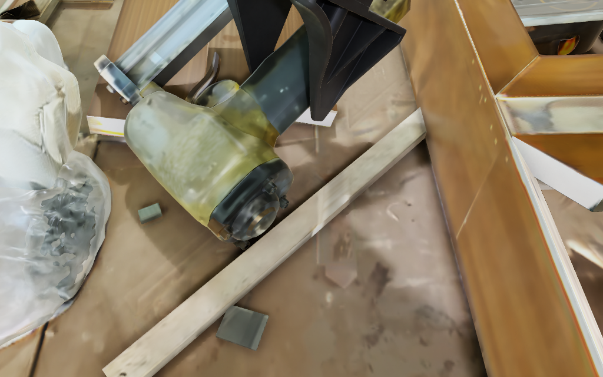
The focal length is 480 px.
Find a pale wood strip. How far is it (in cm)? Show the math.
Position in the image: (276, 243)
Opposite edges: (260, 238), (281, 263)
Size in pixels = sqrt((281 - 260)^2 + (263 - 238)^2) = 33 px
True size: about 2.2 cm
Depth = focal length * true size / size in pixels = 480 * 2.2 / 33 = 32.0 cm
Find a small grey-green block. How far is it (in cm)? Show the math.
Position in the image: (143, 215)
Opposite edges: (139, 217), (160, 209)
Size in pixels = sqrt((160 - 139)^2 + (217 - 209)^2) = 22 px
True size: about 1.5 cm
Depth = focal length * true size / size in pixels = 480 * 1.5 / 22 = 32.7 cm
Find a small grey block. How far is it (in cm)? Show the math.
Position in the image: (249, 326)
Opposite edges: (222, 319), (262, 333)
Size in pixels = sqrt((262 - 222)^2 + (333 - 319)^2) = 42 px
True size: about 2.7 cm
Depth = focal length * true size / size in pixels = 480 * 2.7 / 42 = 30.9 cm
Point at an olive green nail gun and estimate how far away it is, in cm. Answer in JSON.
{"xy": [202, 172], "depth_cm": 30.2}
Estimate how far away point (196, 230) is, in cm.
34.1
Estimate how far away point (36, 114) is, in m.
0.278
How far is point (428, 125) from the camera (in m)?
0.392
